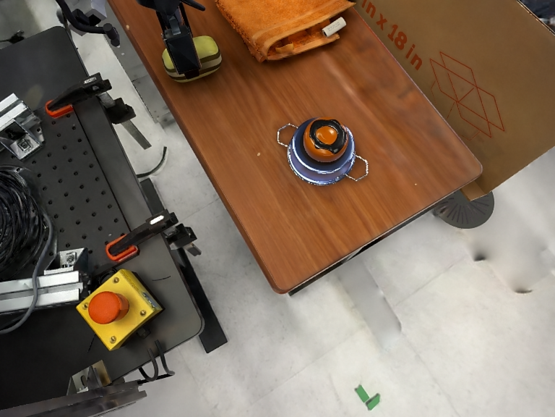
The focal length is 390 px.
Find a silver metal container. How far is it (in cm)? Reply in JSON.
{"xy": [331, 169], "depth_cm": 53.3}
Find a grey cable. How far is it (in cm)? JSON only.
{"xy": [20, 321], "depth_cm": 49.6}
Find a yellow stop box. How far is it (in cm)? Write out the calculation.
Location: (125, 295)
Edge pixels: (101, 285), (144, 338)
Apparent size = √((144 − 101)² + (338 − 285)²) = 68 px
True size ≈ 9.1 cm
Depth = focal length × true size / apparent size = 390 × 9.1 / 68 = 52.2 cm
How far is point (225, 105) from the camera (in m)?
0.60
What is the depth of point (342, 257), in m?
0.53
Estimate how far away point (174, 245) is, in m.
0.64
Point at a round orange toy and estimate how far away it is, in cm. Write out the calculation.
Location: (328, 138)
Edge pixels: (303, 139), (348, 139)
Apparent size = 348 − 303 = 45 px
True size ≈ 5.9 cm
Depth = focal length × true size / apparent size = 390 × 5.9 / 45 = 51.1 cm
